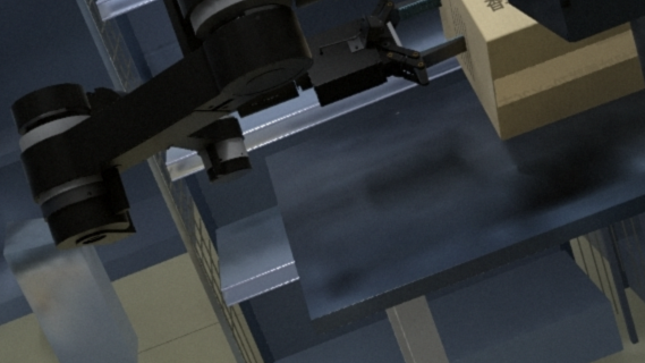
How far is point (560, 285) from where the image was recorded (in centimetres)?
220.5

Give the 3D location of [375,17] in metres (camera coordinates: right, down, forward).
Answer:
(0.068, -0.211, 1.335)

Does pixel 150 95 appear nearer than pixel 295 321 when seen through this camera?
Yes

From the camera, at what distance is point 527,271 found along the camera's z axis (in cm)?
229.9

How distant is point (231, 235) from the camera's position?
213.4cm

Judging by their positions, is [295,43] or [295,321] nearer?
[295,43]

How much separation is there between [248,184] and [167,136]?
124.3 centimetres

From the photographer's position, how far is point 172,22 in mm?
902

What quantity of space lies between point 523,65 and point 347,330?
119.3 centimetres

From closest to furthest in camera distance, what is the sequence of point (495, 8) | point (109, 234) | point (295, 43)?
point (295, 43), point (109, 234), point (495, 8)

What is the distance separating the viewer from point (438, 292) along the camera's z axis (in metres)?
2.323

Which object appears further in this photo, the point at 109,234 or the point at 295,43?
the point at 109,234

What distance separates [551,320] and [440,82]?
0.533m

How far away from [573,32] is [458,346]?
1364 mm

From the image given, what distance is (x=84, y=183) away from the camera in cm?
95.9

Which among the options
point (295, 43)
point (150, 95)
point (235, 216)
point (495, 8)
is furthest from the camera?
point (235, 216)

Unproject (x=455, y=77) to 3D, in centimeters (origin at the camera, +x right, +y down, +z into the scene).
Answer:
(27.4, -21.5, 215.8)

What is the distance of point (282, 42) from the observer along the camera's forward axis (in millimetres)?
842

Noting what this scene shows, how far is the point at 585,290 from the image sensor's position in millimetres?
2154

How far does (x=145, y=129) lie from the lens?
0.914m

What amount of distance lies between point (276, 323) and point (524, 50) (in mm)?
1214

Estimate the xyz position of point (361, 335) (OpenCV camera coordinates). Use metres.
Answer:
(0.085, 0.340, 2.298)

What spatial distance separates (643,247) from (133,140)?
1.567 meters
